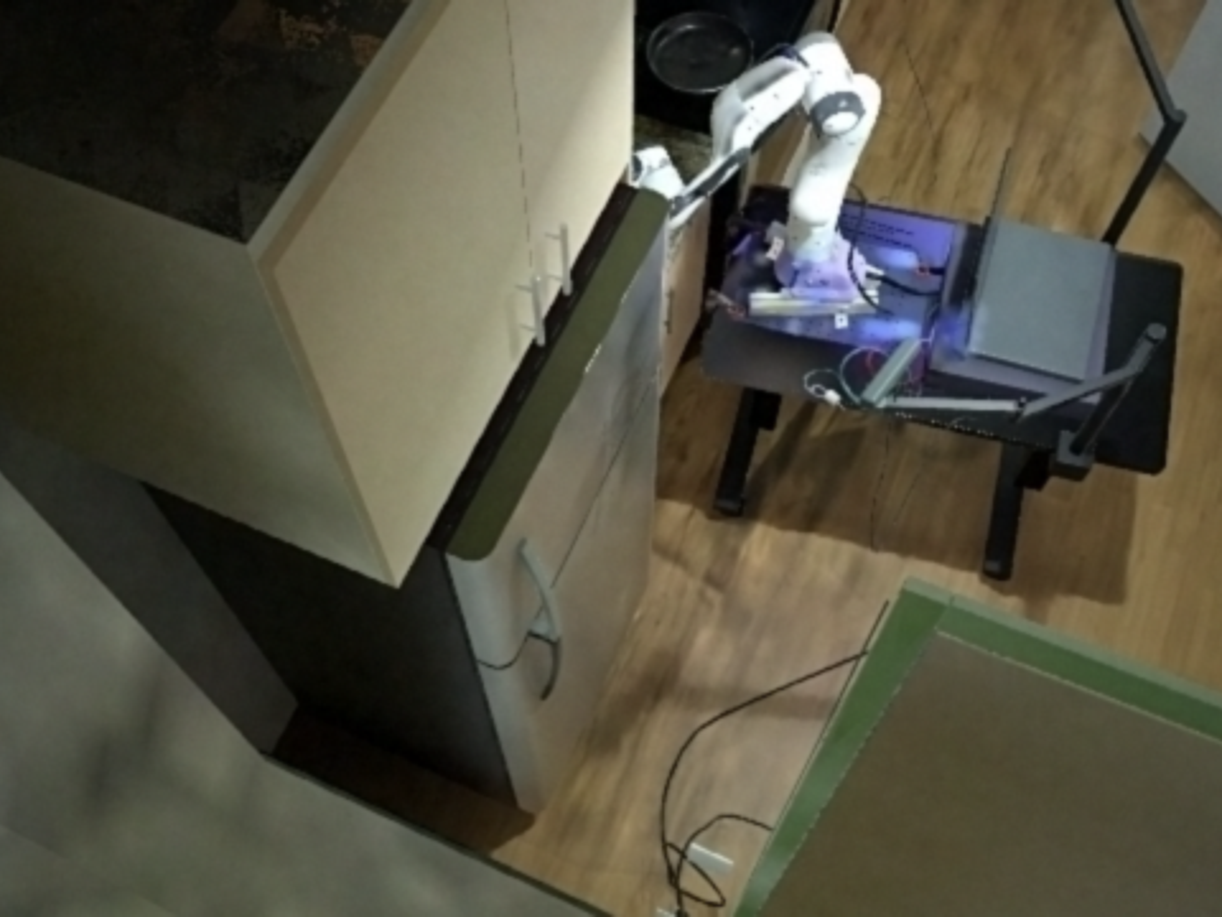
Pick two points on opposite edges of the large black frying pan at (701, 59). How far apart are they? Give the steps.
Physical size ≈ 27.4 cm
Edge pixels: (646, 54), (752, 54)
Apparent size = 752 − 646 = 106 px
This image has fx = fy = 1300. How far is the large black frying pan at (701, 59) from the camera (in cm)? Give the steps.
Distance = focal length × physical size / apparent size = 1300 × 27.4 / 106 = 336.0 cm
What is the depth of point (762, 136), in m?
3.36
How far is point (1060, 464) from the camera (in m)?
2.99
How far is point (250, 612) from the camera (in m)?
2.85
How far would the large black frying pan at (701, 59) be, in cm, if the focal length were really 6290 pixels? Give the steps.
Distance = focal length × physical size / apparent size = 6290 × 27.4 / 106 = 1625.9 cm
